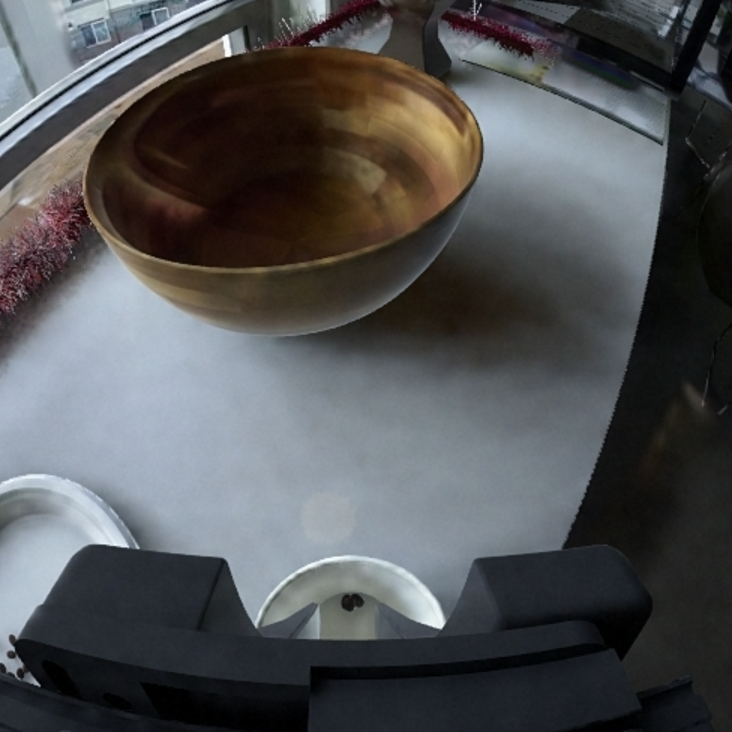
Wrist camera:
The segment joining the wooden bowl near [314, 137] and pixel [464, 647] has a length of 0.49 m.
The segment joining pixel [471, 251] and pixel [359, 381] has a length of 0.18 m.
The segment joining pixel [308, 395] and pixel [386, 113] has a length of 0.28 m.
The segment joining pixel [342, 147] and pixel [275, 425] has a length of 0.29 m.
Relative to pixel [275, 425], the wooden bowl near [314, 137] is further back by 0.10 m.
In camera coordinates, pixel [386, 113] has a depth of 0.41 m.
